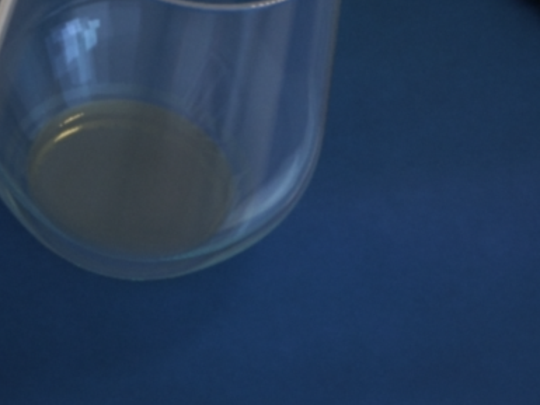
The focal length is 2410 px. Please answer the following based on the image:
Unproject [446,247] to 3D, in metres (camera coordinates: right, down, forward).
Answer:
(0.047, 0.012, 0.634)

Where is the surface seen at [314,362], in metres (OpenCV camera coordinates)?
(0.011, 0.040, 0.602)

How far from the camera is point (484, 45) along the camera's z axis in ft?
2.244

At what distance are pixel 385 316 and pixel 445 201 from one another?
0.044 meters

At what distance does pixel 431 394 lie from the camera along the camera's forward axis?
60.3cm

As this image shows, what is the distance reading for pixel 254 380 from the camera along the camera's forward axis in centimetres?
59.5

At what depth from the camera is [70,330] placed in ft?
1.949

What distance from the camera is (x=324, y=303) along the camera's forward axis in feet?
2.017

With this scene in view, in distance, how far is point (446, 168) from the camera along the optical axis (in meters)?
0.652

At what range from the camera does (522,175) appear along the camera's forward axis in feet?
2.151

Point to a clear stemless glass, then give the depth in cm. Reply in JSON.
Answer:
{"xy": [160, 51], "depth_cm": 53.2}

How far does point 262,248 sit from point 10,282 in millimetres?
67

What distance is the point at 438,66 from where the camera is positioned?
675 mm
